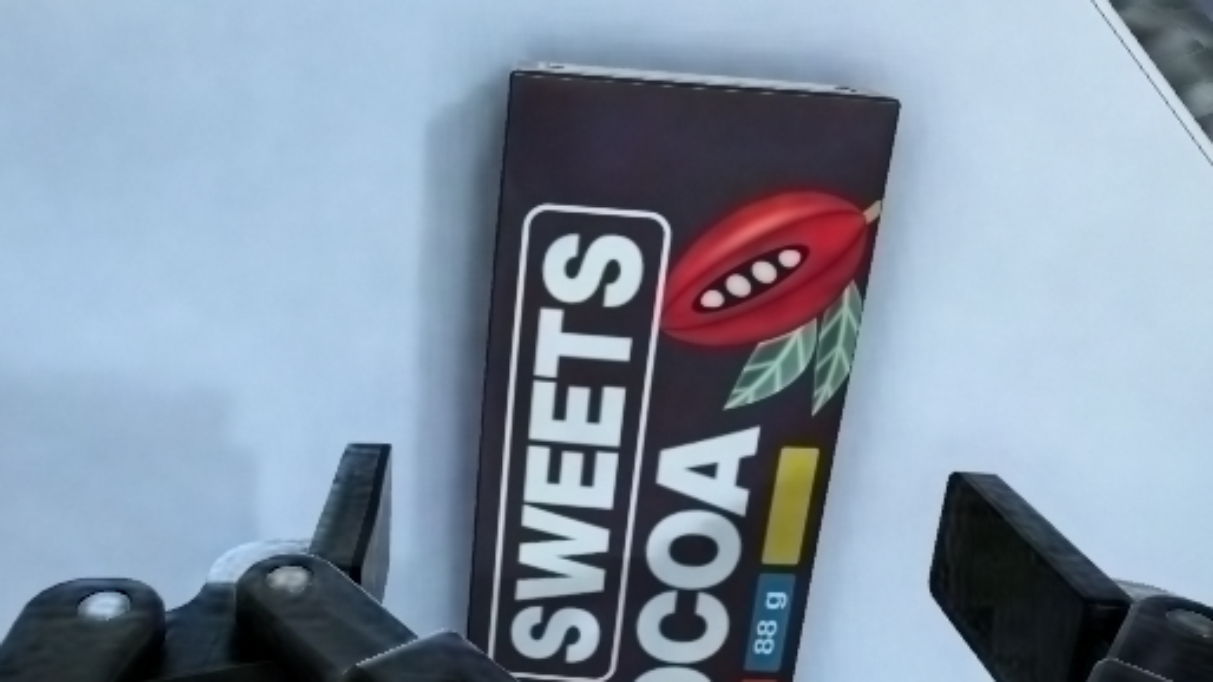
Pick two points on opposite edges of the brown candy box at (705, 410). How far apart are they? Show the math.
Physical span ≈ 6.3 cm
Edges: (484, 391), (840, 423)
Apparent span = √((840 - 484)² + (423 - 391)²) = 357 px
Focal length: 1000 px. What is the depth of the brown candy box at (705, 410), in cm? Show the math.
Distance from the camera = focal length × physical span / apparent span = 1000 × 6.3 / 357 = 17.6 cm
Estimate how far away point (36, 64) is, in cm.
18.1
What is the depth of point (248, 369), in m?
0.197
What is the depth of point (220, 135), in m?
0.184
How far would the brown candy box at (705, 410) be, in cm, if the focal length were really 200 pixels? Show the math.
Distance from the camera = focal length × physical span / apparent span = 200 × 6.3 / 357 = 3.5 cm
